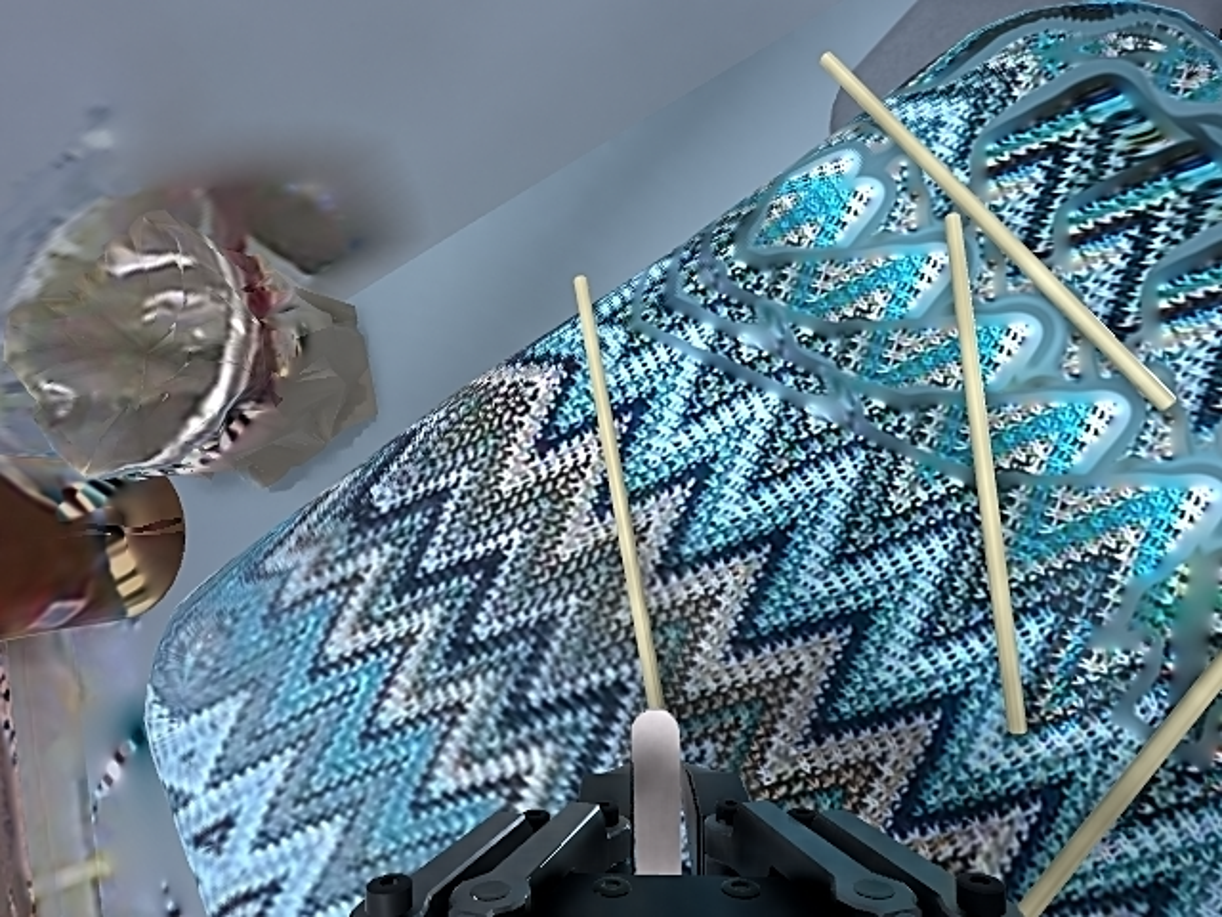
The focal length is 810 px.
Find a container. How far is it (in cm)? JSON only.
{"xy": [123, 384], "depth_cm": 77.7}
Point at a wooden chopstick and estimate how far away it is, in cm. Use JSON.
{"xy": [1106, 807], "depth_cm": 27.4}
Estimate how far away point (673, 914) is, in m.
0.116
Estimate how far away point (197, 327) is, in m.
0.726
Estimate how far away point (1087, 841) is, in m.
0.274
